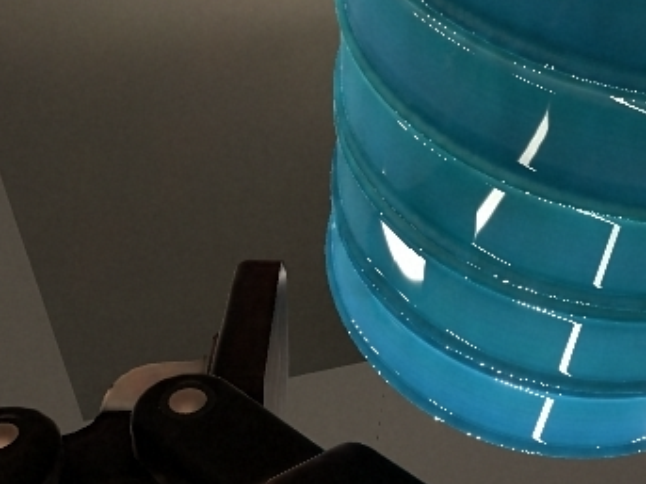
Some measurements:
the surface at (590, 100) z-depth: 9 cm
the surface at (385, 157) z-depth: 12 cm
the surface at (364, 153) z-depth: 12 cm
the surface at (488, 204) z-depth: 11 cm
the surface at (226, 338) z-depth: 13 cm
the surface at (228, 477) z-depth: 10 cm
